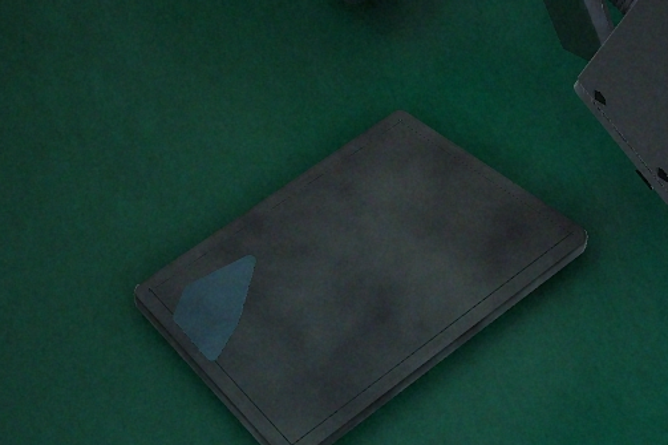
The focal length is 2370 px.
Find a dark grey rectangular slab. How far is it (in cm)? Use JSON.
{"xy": [336, 299], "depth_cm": 75.3}
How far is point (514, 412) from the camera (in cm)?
75.3
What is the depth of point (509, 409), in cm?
75.3
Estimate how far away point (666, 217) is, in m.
0.786
